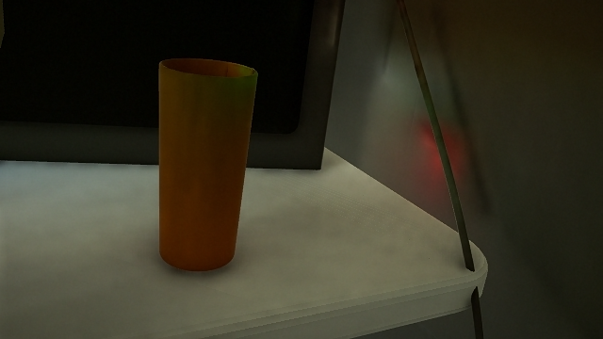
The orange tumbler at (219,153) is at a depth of 29.9 centimetres.
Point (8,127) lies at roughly 44.7 centimetres from the camera.
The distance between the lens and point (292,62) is 47.5 centimetres.
